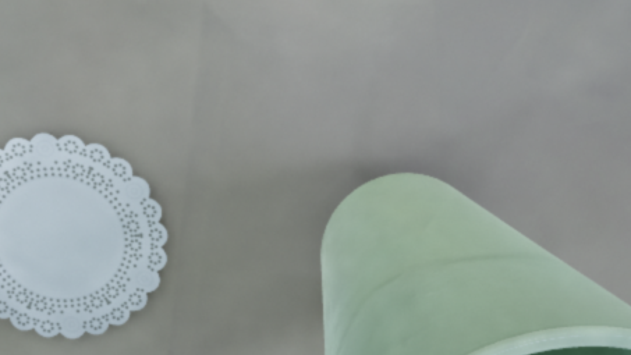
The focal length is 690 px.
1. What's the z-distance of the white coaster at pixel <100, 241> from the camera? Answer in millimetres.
approximately 315 millimetres
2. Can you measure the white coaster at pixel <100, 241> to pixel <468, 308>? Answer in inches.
approximately 8.6 inches
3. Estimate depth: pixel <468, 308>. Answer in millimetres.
approximately 138 millimetres
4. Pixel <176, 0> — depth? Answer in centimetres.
approximately 29.3 centimetres
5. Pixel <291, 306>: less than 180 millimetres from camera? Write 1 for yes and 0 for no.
0
